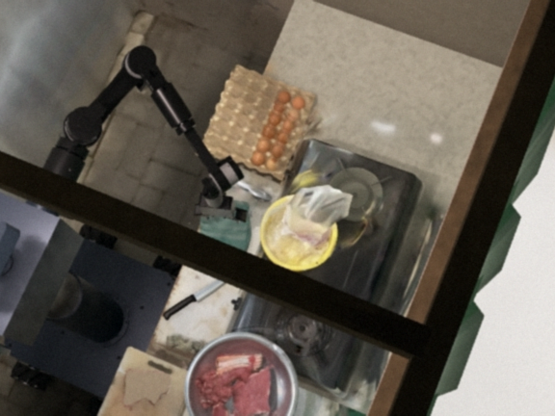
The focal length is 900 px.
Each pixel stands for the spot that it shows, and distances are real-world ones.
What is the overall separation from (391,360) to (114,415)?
1.079 m

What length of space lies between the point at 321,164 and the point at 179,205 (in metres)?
0.927

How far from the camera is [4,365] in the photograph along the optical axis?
3.354 meters

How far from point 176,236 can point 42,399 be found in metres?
2.378

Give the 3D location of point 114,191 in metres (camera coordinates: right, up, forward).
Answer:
(-0.639, 0.066, 3.507)

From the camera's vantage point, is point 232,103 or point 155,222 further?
point 232,103

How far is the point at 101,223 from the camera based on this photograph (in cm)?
116.8

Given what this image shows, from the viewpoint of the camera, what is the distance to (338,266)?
2.638m

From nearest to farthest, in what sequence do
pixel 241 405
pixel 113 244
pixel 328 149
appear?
pixel 241 405 < pixel 328 149 < pixel 113 244

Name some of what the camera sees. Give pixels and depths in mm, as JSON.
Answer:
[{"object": "yellow basket", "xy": [264, 223], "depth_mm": 2583}, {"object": "raw meat slice", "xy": [243, 396], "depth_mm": 2531}, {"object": "silver kitchen knife", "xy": [202, 296], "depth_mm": 2749}, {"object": "egg tray", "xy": [235, 104], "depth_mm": 2890}]

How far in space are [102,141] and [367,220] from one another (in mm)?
1352

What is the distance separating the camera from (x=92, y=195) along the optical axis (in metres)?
1.178

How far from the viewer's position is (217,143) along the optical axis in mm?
2875

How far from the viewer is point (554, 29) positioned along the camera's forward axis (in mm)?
1213

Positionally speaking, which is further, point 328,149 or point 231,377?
point 328,149

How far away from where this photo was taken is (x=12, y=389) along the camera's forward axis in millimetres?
3331

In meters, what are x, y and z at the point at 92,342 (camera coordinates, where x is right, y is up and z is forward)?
(-0.635, -0.463, 3.081)

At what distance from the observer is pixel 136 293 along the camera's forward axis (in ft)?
10.270
